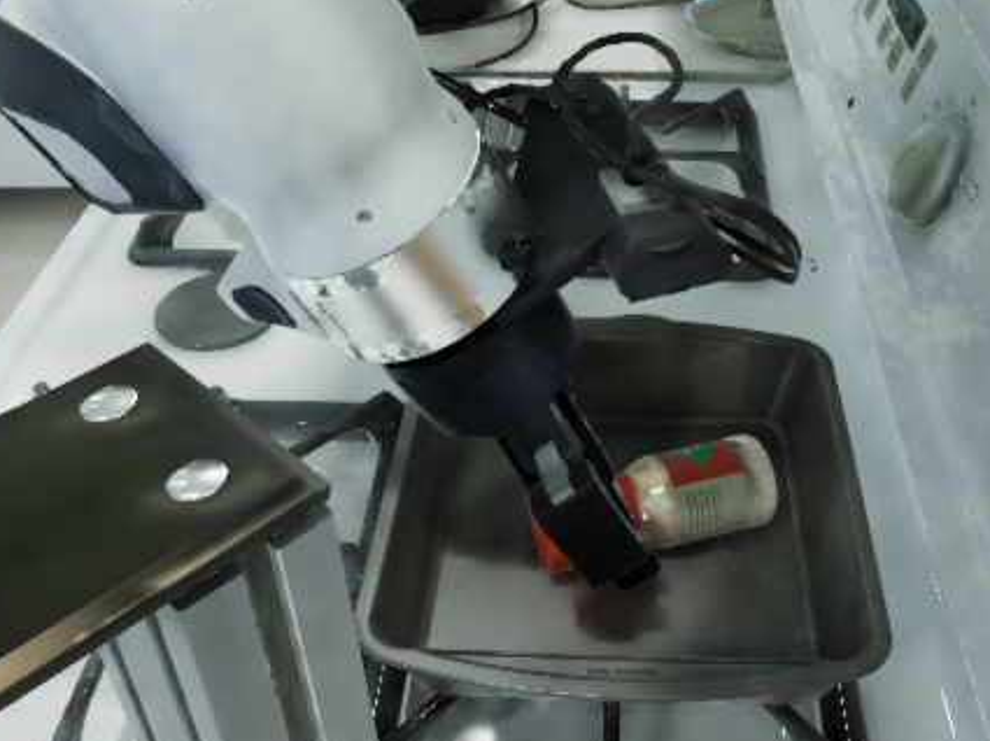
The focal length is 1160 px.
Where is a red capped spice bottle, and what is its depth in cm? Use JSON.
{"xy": [688, 476], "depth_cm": 54.4}
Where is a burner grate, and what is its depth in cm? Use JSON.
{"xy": [145, 241], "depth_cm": 80.5}
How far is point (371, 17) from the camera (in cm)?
34.9
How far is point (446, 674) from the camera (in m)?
0.450
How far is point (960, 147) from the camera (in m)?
0.513
